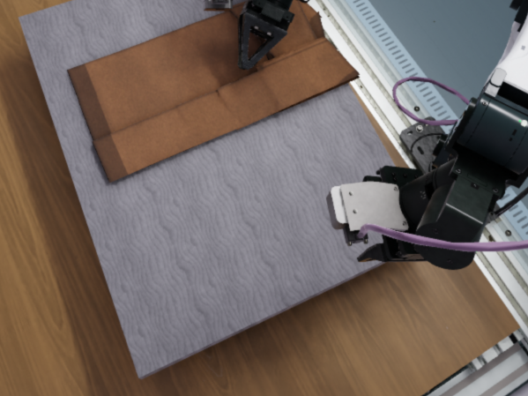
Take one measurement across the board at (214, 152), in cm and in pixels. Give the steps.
Actual span: about 44.0 cm
Opposite edges: (78, 198), (360, 104)
Span in pixels = sqrt((360 - 78)^2 + (198 - 104)^2) = 297 px
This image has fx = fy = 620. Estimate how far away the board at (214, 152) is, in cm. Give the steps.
Distance = focal length * actual span / span in pixels = 620 * 44.0 / 297 = 91.9 cm
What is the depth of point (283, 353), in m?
0.88
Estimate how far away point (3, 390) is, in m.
0.84
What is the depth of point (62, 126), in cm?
92.8
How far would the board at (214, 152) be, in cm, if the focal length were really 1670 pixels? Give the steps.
Distance = focal length * actual span / span in pixels = 1670 * 44.0 / 297 = 247.4 cm
